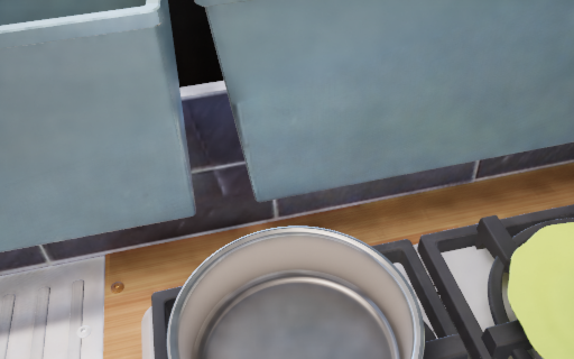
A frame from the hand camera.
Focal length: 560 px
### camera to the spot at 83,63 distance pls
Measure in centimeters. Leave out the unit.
20.0

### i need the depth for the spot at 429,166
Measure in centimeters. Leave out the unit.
29.1

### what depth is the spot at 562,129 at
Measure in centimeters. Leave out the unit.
29.3

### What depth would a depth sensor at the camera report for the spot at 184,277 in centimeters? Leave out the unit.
30.7

